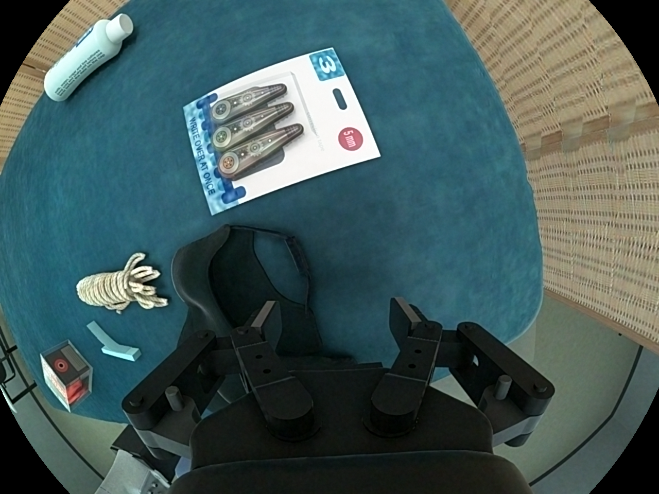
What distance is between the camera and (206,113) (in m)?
0.202

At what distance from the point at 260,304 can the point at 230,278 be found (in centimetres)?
4.0

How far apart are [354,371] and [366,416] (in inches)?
0.88

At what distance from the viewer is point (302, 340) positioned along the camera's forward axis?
23.3 cm

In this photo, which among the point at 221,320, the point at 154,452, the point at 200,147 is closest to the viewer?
the point at 154,452

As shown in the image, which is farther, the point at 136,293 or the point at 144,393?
the point at 136,293

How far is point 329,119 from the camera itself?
0.670 ft

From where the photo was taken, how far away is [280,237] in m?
0.221

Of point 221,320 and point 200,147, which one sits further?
point 200,147

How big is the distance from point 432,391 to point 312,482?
58mm

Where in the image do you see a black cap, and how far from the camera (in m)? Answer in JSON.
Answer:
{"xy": [300, 333], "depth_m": 0.232}

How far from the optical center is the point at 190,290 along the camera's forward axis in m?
0.181

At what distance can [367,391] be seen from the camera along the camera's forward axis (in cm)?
6.5

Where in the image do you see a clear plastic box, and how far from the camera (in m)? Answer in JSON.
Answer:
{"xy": [82, 371], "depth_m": 0.240}

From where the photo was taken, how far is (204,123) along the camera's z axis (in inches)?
8.00

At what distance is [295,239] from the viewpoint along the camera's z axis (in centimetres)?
21.4

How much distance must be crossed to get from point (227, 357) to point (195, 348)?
0.016 meters

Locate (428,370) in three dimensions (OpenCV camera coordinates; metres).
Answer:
(0.030, 0.037, 0.064)

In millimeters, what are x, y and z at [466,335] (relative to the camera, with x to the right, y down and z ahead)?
(58, 37, 89)
